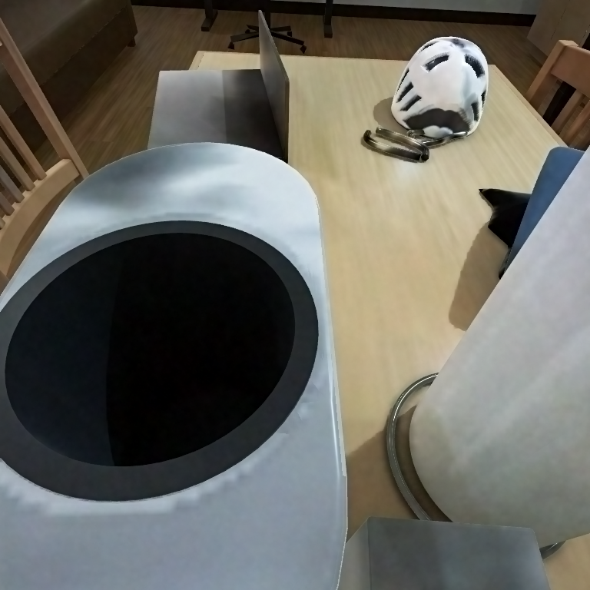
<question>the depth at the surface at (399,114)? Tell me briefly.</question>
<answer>Maybe 74.8 centimetres.</answer>
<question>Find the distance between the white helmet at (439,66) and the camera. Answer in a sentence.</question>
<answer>I'd estimate 66.5 centimetres.</answer>
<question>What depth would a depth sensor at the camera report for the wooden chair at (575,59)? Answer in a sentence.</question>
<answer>The depth is 78.8 centimetres.</answer>
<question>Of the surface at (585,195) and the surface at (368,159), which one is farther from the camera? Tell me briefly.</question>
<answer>Looks like the surface at (368,159).</answer>
